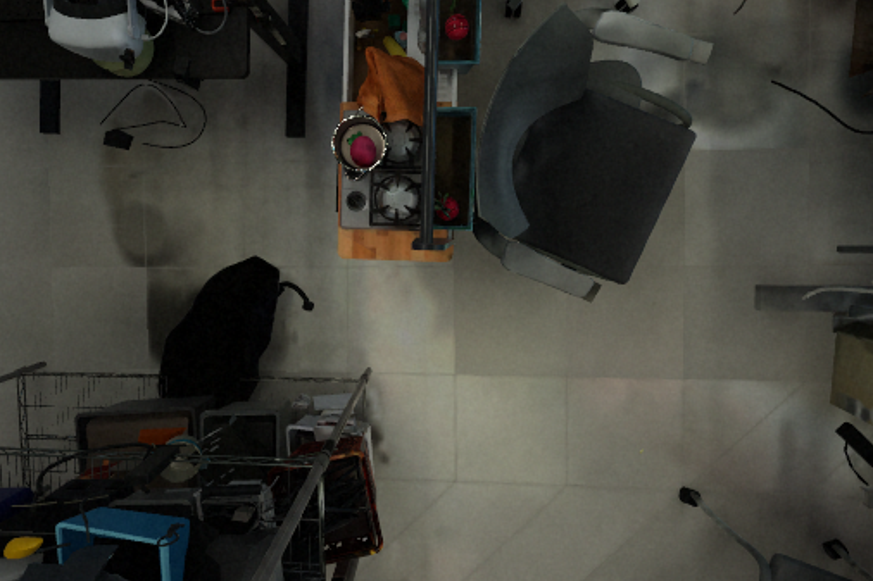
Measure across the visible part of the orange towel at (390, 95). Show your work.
Real size ≈ 16.2 cm
Edges: (388, 122), (394, 55)
Size in the image = √((394 − 388)² + (122 − 55)²) = 67 px
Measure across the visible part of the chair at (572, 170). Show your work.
Real size ≈ 61.6 cm
Edges: (530, 279), (633, 15)
Size in the image = √((633 − 530)² + (279 − 15)²) = 283 px
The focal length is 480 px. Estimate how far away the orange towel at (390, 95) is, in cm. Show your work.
Depth = focal length × real size ÷ size in the image = 480 × 16.2 ÷ 67 = 116.1 cm
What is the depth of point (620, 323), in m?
1.714
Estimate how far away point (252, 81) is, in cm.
182.3
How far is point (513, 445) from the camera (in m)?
1.764
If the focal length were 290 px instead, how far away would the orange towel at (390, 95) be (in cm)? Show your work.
Depth = focal length × real size ÷ size in the image = 290 × 16.2 ÷ 67 = 70.1 cm
